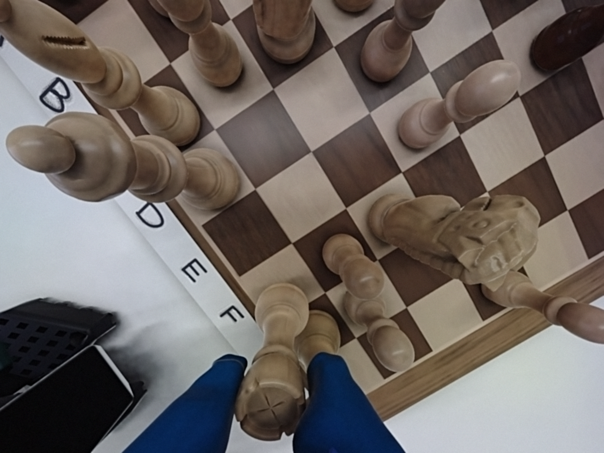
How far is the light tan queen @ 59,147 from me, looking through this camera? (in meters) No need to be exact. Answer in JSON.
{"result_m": 0.04}

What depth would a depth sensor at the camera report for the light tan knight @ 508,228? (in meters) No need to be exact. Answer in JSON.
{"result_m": 0.06}

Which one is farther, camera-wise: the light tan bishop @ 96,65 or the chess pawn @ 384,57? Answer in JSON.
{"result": "chess pawn"}

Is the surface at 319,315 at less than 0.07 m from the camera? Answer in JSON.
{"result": false}

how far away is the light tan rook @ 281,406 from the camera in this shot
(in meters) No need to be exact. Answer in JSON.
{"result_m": 0.06}

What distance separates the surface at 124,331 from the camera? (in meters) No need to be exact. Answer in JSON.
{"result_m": 0.14}

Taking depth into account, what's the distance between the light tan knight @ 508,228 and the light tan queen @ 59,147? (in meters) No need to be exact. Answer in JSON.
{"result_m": 0.11}

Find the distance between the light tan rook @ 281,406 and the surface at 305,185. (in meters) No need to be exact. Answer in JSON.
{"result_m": 0.10}

